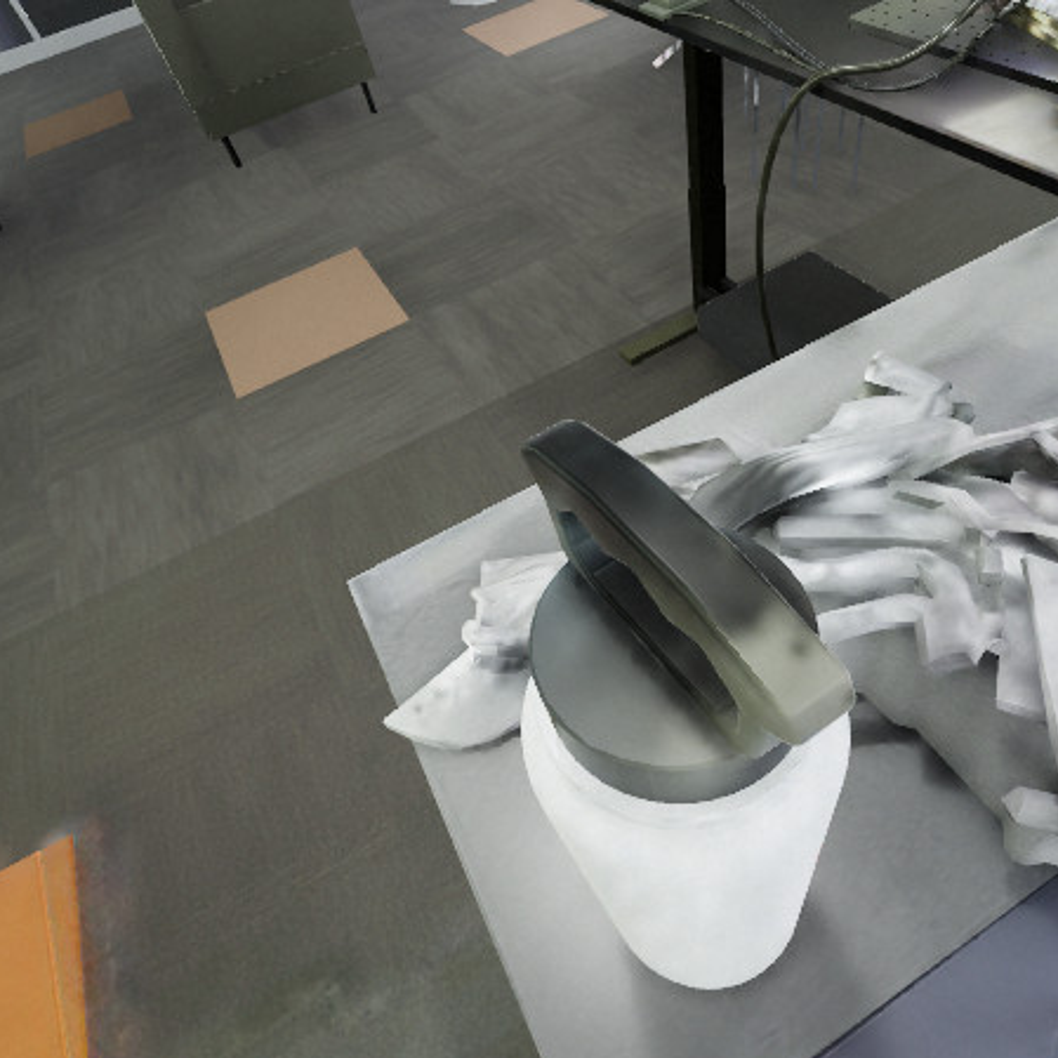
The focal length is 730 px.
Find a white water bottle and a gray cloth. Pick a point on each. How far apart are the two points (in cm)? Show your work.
White water bottle: pixel (743, 863), depth ≈ 17.4 cm
Gray cloth: pixel (957, 613), depth ≈ 31.3 cm
Gap in the image plane ≈ 13.4 cm
Depth gap = 31.3 - 17.4 = 13.9 cm
Straight-line distance = √(gap in the image plane² + depth gap²) = √(13.4² + 13.9²) = 19.3 cm
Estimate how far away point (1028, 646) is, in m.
0.306
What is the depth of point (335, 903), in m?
1.336
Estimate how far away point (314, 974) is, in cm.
127.0
